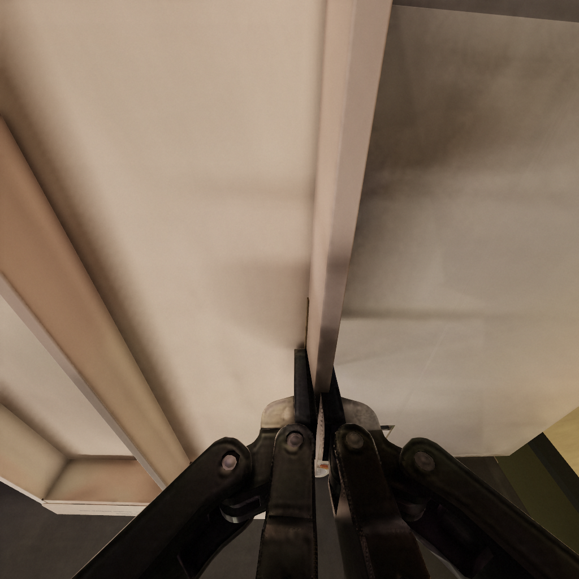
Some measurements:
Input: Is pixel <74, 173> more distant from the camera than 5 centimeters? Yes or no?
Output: yes
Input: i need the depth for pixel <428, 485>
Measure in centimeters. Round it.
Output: Pixel <428, 485> sits about 7 centimeters away.
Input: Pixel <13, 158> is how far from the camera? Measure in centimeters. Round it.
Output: About 7 centimeters.
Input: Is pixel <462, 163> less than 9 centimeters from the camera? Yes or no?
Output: no
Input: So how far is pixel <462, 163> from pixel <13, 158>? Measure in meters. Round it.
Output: My estimate is 0.28 meters.
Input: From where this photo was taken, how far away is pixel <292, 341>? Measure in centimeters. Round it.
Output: Somewhere near 12 centimeters.
